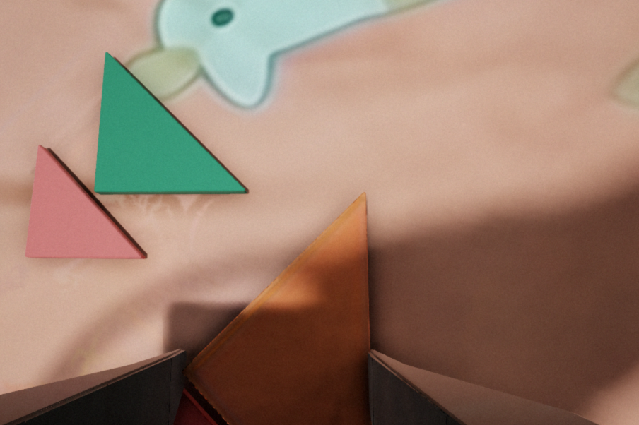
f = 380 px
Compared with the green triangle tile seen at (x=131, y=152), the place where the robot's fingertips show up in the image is lower.
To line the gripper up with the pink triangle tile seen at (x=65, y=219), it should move 0.081 m to the left and 0.061 m up.
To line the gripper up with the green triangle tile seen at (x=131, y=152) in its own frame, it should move 0.058 m to the left and 0.087 m up.
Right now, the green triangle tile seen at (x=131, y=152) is 0.105 m from the gripper tips.
